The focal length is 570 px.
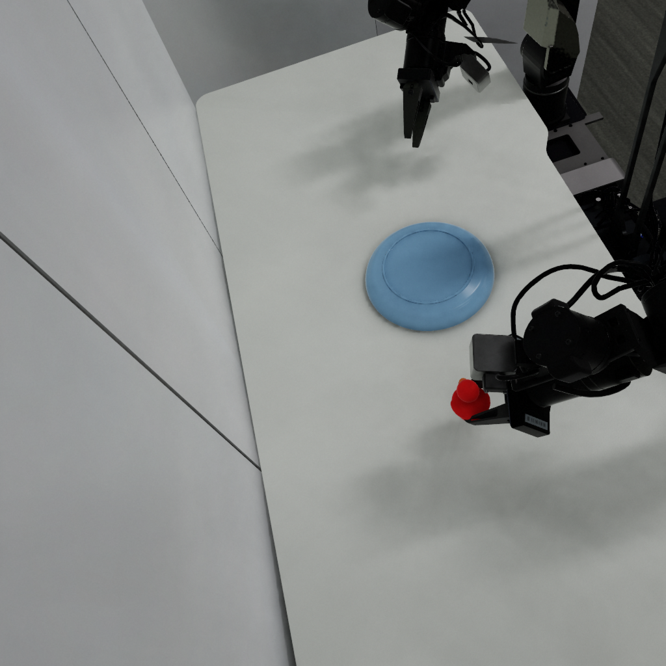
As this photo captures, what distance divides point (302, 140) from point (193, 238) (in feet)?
1.186

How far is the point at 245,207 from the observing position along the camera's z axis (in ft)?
3.370

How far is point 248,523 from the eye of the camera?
2.223 feet

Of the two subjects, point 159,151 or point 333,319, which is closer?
point 159,151

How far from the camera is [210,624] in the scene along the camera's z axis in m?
0.494

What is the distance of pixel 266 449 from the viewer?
2.626ft

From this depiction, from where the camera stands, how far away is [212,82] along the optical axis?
1.458 meters

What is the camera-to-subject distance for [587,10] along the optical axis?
154.0 cm

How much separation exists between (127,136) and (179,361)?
280 millimetres

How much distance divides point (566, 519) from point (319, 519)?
0.993 ft

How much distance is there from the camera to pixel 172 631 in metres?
0.424

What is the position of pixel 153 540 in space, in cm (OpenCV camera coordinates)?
(-13.6, 15.7, 43.3)

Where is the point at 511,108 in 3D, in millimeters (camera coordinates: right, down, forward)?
(317, -398, 1018)

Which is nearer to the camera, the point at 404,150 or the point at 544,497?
the point at 544,497

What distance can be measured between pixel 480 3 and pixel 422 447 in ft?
4.044

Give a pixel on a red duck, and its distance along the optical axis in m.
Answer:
[468,399], 0.669 m

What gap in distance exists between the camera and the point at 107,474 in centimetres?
39.3

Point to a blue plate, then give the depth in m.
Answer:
[443, 296], 0.830 m

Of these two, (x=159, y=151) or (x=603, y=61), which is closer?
(x=159, y=151)
